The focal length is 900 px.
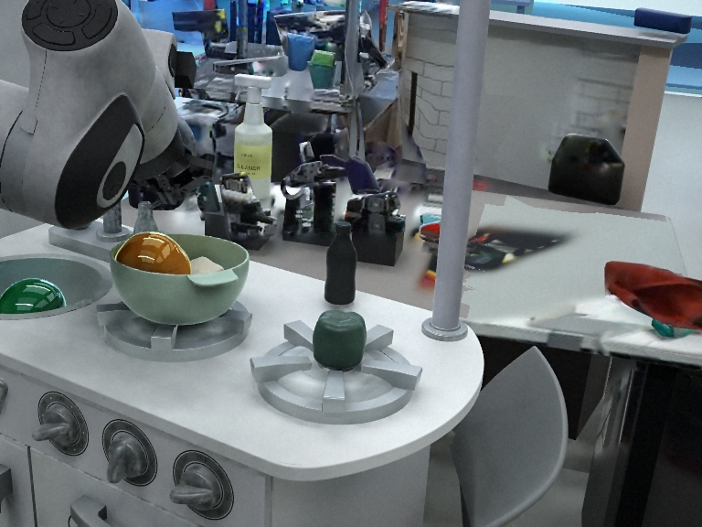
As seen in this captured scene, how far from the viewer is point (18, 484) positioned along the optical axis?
2.684 feet

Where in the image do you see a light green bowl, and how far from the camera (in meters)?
[207,296], 0.743 meters

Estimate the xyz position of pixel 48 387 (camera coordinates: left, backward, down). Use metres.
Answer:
(0.253, -0.752, 0.104)

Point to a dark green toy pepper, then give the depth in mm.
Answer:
(339, 338), 712 mm

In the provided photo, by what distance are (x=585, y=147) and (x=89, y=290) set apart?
1.441 meters

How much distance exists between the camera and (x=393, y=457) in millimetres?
664

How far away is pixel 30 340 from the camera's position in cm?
78.8

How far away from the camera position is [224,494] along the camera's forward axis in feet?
2.229

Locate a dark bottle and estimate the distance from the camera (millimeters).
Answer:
(338, 262), 868 millimeters

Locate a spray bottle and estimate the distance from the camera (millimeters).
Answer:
(256, 150), 1910 millimeters

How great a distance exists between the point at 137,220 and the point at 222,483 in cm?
37.1

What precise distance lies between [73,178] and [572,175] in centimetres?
162.9

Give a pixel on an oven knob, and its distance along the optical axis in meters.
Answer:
(122,453), 0.705 meters

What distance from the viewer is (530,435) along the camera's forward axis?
0.941 metres

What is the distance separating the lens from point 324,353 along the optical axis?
0.718 m

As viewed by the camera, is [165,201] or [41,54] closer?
[41,54]

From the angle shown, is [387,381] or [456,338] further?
[456,338]

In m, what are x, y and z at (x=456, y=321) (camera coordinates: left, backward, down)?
(-0.098, -0.836, 0.054)

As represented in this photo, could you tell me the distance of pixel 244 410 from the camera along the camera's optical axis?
2.295 feet

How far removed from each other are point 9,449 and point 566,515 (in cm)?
150.2

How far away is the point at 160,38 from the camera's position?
81.8 cm

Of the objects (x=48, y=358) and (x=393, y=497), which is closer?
(x=48, y=358)
